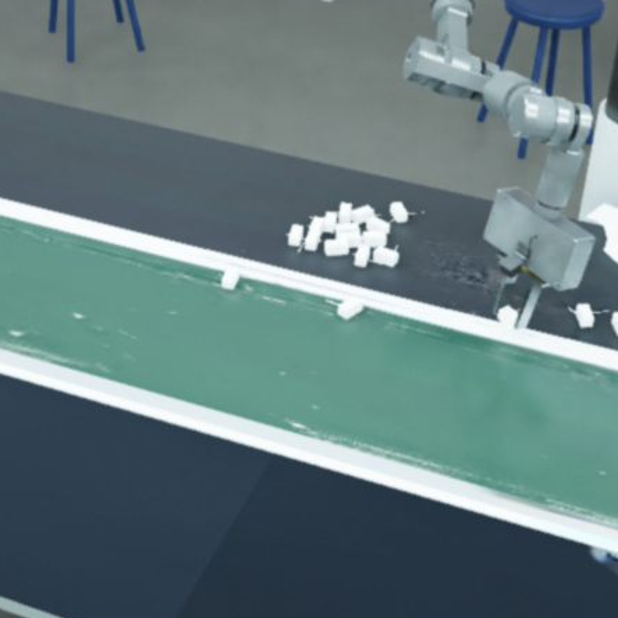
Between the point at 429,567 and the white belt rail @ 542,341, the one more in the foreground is the point at 429,567.
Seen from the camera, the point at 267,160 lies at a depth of 233 cm.
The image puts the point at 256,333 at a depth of 191 cm.
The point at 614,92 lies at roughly 221 cm from the camera.
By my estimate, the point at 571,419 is 177 cm from the camera.
